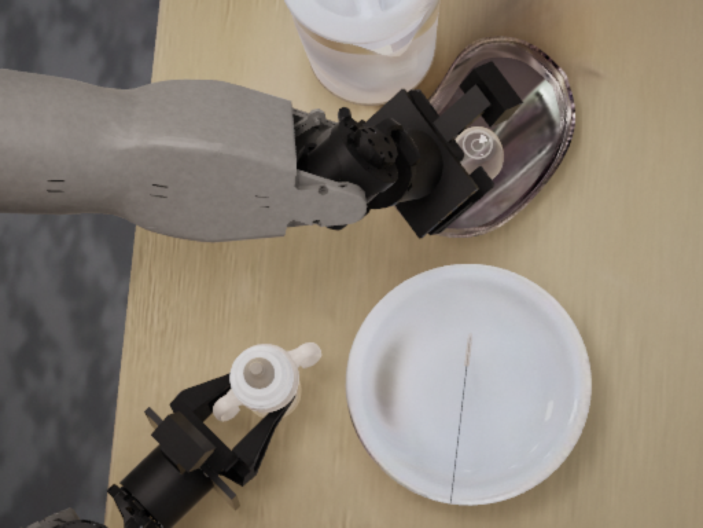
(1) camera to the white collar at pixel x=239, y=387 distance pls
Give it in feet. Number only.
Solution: 5.5
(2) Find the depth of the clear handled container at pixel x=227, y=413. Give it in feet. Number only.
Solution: 5.7
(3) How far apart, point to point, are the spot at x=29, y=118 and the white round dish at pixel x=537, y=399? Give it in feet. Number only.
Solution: 1.7
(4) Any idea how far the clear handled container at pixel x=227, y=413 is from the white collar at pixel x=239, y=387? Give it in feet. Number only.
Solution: 0.2
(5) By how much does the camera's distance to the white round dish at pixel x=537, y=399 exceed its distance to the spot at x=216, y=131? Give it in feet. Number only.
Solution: 0.8
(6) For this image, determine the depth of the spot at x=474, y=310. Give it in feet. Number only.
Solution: 5.8
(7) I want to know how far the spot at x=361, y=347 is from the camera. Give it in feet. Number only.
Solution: 5.7
